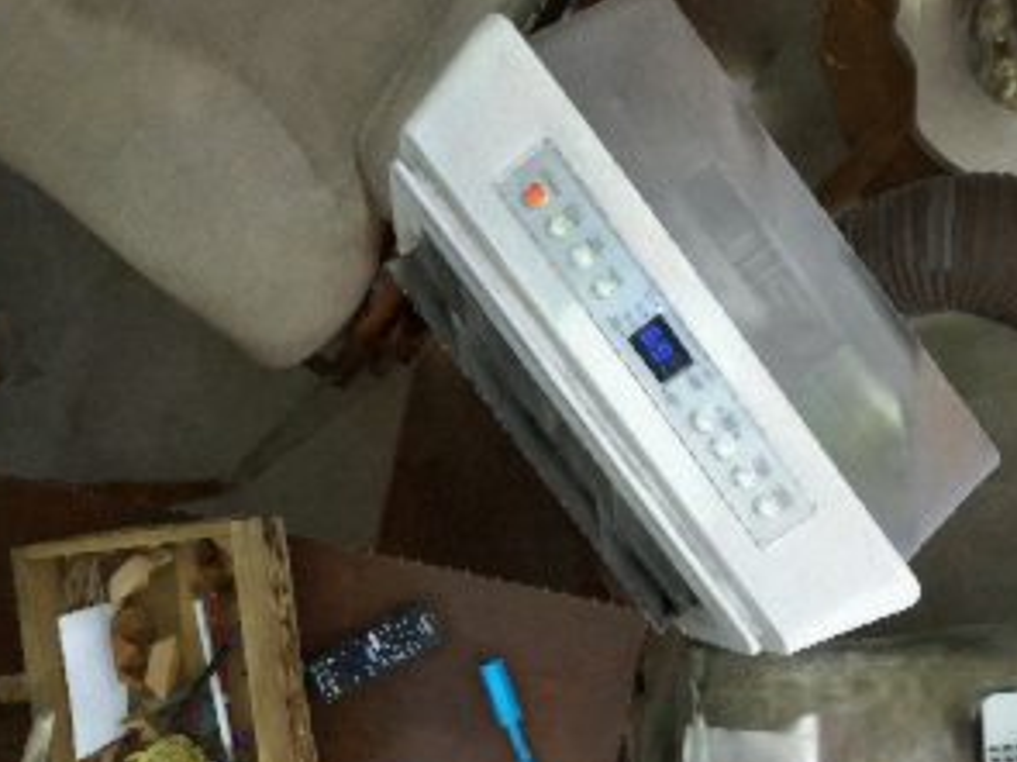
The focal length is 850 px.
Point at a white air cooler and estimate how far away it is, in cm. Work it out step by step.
Location: (629, 146)
Opposite edges: (471, 34), (887, 613)
Apparent size = √((887 - 471)² + (613 - 34)²) = 713 px
Actual size ≈ 47.8 cm
Depth = focal length · actual size / apparent size = 850 · 47.8 / 713 = 57.0 cm
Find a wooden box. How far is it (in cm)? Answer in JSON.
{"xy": [74, 580], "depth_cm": 76.6}
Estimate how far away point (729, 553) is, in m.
0.588
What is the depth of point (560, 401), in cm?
60.6
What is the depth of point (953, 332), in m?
1.406
